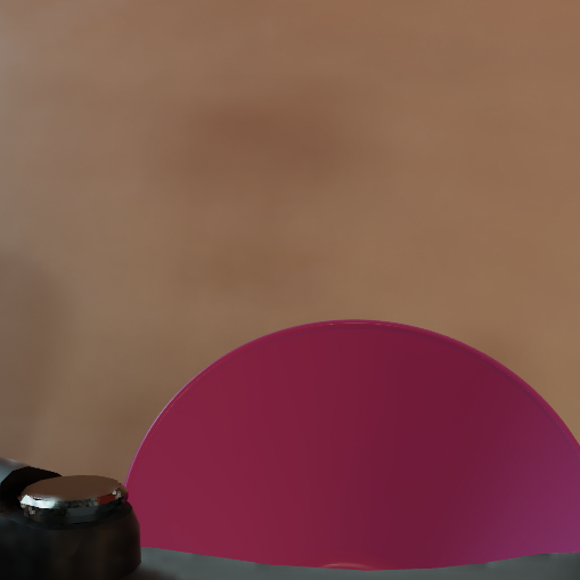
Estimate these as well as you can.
Prompt: How far off is point (568, 565) from whoever took this picture?
Response: Roughly 2.7 in

Prompt: What's the range from the camera to point (108, 519)?
Response: Roughly 2.4 in

Prompt: Would you say point (25, 497) sits under 5.5 in away from the camera? (yes/no)
Response: Yes

Prompt: What's the distance between point (321, 571) and point (24, 483)?
Response: Roughly 0.9 in

Prompt: Guess how far point (24, 483) is from the lens.
Response: Roughly 2.6 in

Prompt: distance camera point (321, 571)
Response: Roughly 2.6 in

Prompt: What's the distance between point (25, 497) and point (568, 565)?
Response: Roughly 1.7 in

